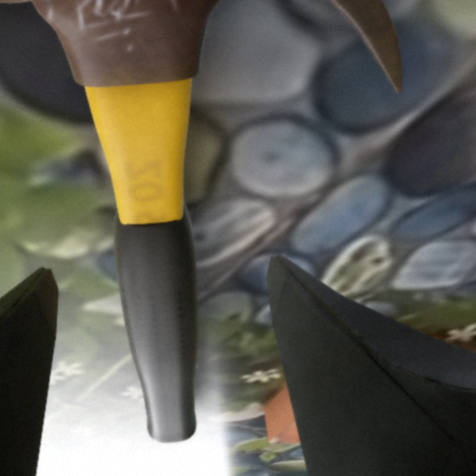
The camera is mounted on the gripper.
<question>Question for the scene: gripper goes 6 cm ahead in its facing direction — is pixel <153, 37> still beyond it?</question>
<answer>no</answer>
<question>In a straight line, how far is pixel <115, 22> from the fingertips? Round it.</question>
<answer>Approximately 6 cm.</answer>
